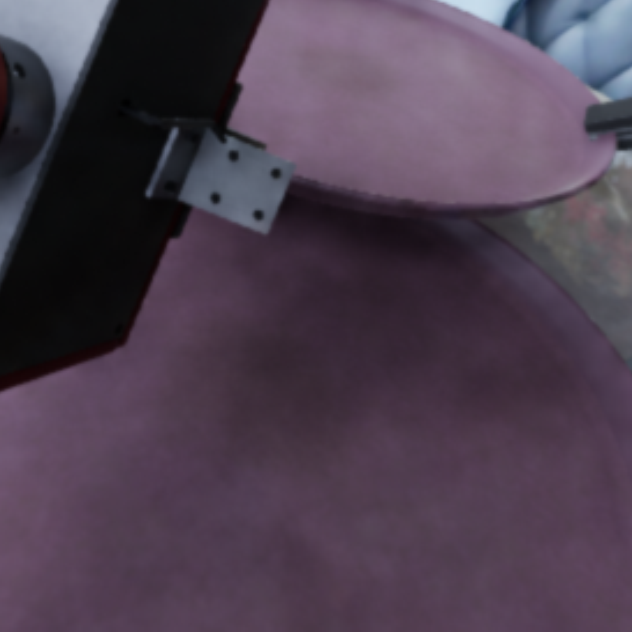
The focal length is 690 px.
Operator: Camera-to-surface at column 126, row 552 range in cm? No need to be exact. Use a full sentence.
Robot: In this image, the depth of the surface at column 126, row 552 is roughly 24 centimetres.
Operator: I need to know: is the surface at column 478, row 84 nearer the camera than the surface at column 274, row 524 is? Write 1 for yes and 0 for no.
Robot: 0
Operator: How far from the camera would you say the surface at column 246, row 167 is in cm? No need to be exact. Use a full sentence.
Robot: The distance between the lens and the surface at column 246, row 167 is 24 centimetres.
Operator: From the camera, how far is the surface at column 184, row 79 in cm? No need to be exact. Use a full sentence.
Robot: The surface at column 184, row 79 sits 21 centimetres from the camera.
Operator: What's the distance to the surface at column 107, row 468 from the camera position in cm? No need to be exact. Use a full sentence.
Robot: The range from the camera to the surface at column 107, row 468 is 26 centimetres.
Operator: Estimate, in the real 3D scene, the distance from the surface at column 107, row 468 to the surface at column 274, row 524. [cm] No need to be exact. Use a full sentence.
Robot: In the real scene, the surface at column 107, row 468 and the surface at column 274, row 524 are separated by 6 centimetres, point to point.
